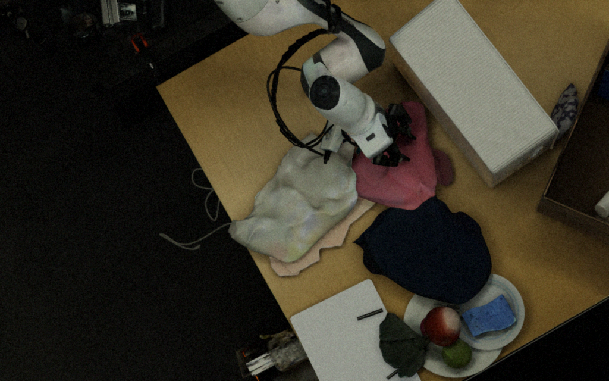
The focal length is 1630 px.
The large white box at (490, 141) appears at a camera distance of 334 centimeters.
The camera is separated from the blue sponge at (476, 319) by 354 centimeters.
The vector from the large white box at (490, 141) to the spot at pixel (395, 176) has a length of 27 centimeters.
